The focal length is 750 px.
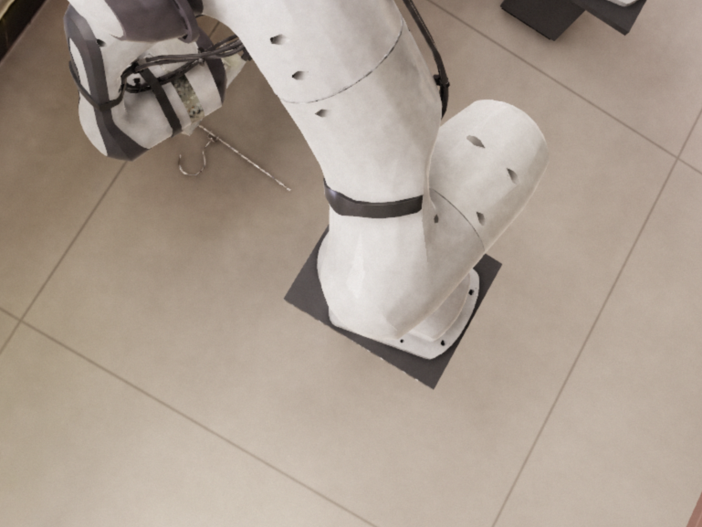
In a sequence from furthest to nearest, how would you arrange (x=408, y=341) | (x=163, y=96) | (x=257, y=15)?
(x=408, y=341)
(x=163, y=96)
(x=257, y=15)

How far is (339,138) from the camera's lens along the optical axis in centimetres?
55.5

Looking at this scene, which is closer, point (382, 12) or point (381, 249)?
point (382, 12)

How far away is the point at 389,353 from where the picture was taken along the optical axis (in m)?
1.004

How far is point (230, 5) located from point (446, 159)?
23.4 cm

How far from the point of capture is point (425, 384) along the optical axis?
100.6 centimetres

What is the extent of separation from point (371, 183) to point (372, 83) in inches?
3.32

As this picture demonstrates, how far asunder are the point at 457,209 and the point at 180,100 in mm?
407

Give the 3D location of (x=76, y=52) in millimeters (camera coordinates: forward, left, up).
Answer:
(743, 272, 208)

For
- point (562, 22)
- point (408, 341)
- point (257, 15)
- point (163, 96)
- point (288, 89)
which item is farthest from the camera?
point (562, 22)

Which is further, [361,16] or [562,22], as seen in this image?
[562,22]

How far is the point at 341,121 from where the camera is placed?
542 millimetres

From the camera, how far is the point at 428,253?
619 mm

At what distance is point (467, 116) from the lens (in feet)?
2.212

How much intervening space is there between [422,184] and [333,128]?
0.087 m

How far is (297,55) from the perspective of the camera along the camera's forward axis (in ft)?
1.658

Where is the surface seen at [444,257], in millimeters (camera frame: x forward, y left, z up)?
(632, -78, 5)

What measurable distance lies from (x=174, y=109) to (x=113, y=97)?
98 mm

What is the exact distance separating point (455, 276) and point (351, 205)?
0.118 metres

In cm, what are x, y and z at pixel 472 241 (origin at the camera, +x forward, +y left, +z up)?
(64.7, -10.4, 1.9)

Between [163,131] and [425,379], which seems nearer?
[163,131]

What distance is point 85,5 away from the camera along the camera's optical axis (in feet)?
1.657

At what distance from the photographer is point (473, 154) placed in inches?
25.48
